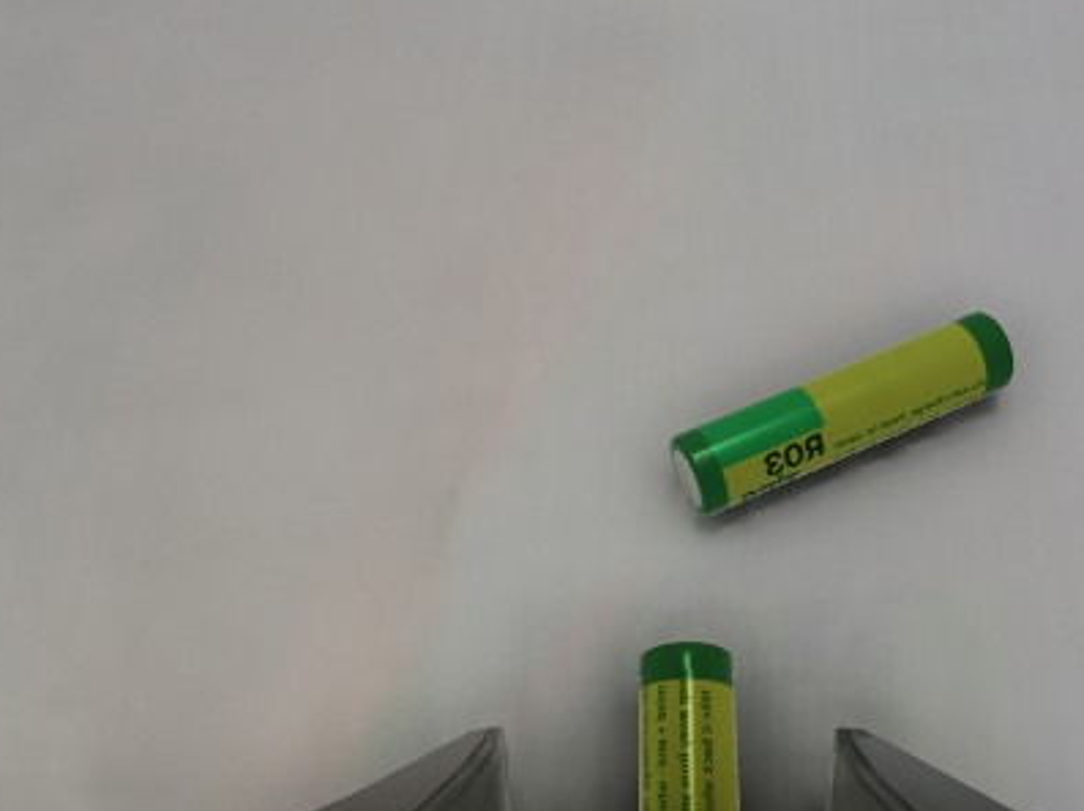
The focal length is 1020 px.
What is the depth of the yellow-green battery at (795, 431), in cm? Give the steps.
True size ≈ 4.3 cm
Edges: (680, 480), (1010, 343)
Apparent size = √((1010 - 680)² + (480 - 343)²) = 357 px
Distance from the camera = focal length × true size / apparent size = 1020 × 4.3 / 357 = 12.3 cm
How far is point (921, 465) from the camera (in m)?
0.127
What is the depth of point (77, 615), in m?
0.118
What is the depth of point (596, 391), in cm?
13.1
